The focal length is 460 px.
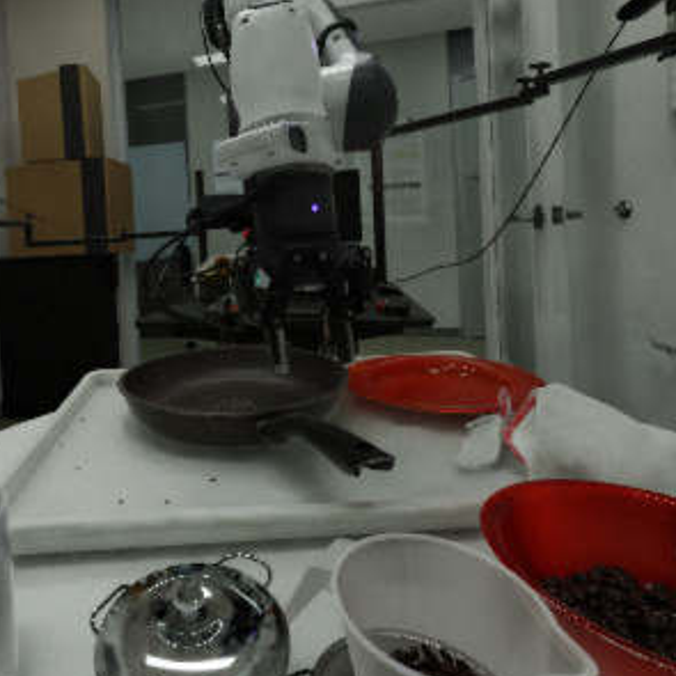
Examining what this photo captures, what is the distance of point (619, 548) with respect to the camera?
404 mm

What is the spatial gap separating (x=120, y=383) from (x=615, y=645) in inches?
19.33

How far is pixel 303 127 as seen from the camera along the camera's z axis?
0.362 metres

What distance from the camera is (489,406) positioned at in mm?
645

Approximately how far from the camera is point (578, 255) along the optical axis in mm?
2109

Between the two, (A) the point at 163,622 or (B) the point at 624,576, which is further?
(B) the point at 624,576

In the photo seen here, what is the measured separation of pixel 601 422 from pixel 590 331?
1.780 m

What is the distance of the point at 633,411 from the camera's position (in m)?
1.954

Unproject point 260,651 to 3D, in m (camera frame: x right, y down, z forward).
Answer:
(-0.048, 0.136, 0.241)

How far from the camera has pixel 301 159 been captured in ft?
1.185

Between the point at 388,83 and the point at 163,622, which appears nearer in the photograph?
the point at 163,622

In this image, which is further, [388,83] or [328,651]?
[388,83]

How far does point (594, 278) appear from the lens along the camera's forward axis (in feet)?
6.668

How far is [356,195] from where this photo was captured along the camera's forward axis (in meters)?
1.526

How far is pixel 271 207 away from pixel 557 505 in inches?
11.63

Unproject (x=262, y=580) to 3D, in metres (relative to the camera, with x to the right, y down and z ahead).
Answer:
(-0.069, 0.158, 0.356)

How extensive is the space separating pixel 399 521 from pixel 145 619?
22.7cm
